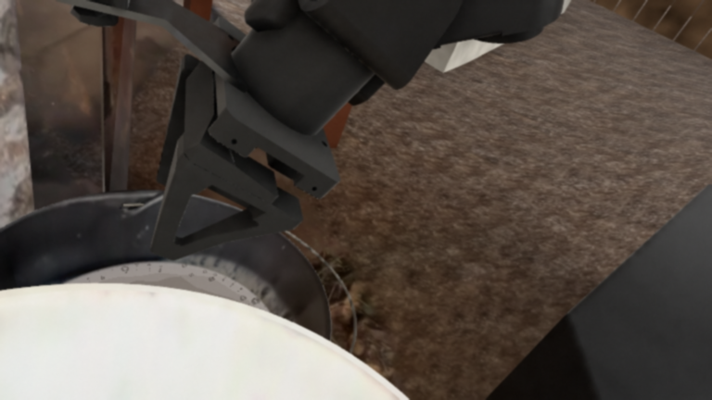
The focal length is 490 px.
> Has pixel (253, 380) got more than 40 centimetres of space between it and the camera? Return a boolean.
False
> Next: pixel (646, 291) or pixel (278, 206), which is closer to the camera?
Pixel (278, 206)
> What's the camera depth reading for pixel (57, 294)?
Approximately 17.7 centimetres
